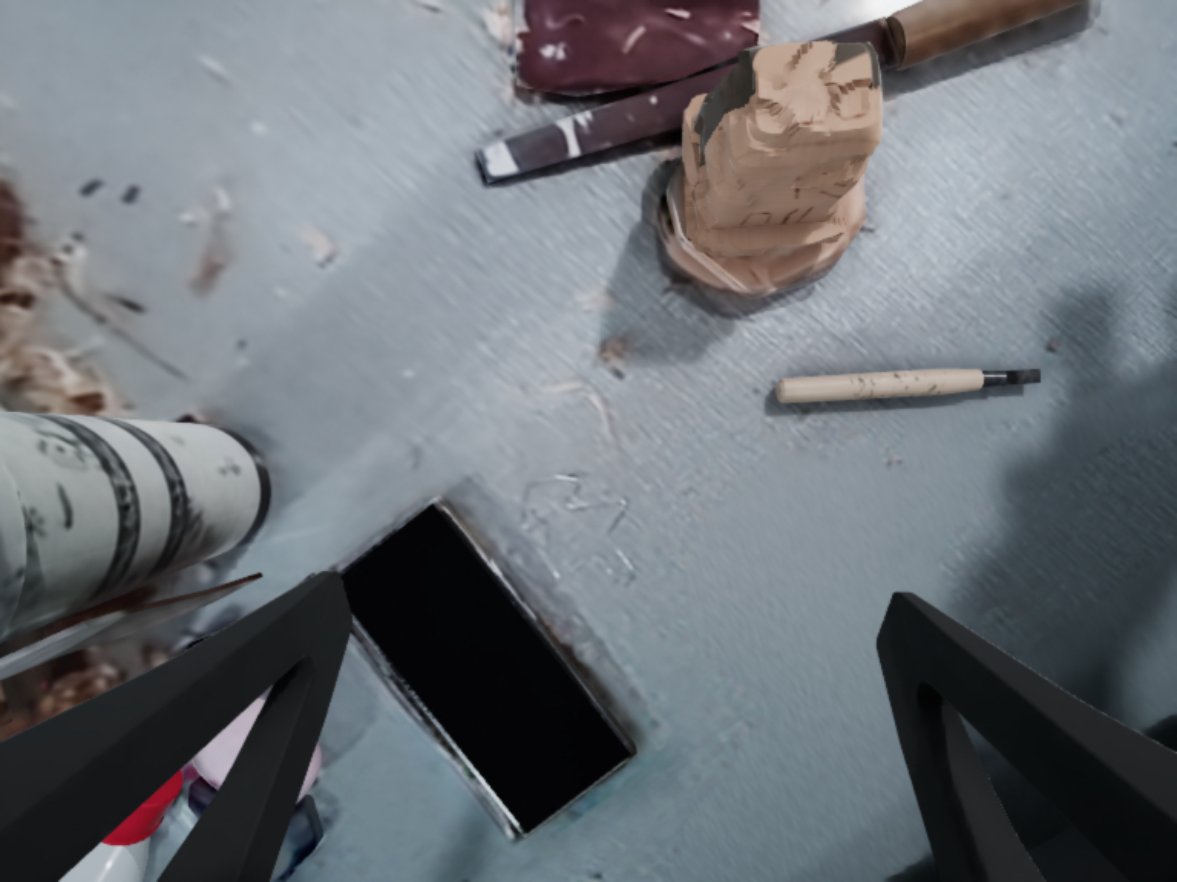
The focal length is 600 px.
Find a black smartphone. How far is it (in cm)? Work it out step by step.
Position in the image: (471, 668)
Opposite edges: (381, 539), (583, 794)
Span in the image = sqrt((583 - 381)^2 + (794 - 539)^2) = 325 px
Physical span ≈ 16.5 cm
Depth = focal length * physical span / span in the image = 600 * 16.5 / 325 = 30.5 cm
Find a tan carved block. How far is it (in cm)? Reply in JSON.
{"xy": [783, 124], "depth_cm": 20.8}
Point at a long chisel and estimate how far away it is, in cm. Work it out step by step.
Position in the image: (627, 115)
Opposite edges: (605, 104), (619, 146)
Span in the image = sqrt((619 - 605)^2 + (146 - 104)^2) = 44 px
Physical span ≈ 2.2 cm
Depth = focal length * physical span / span in the image = 600 * 2.2 / 44 = 30.0 cm
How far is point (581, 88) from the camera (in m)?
0.299
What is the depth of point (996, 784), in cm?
31.0
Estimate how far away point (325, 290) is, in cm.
31.1
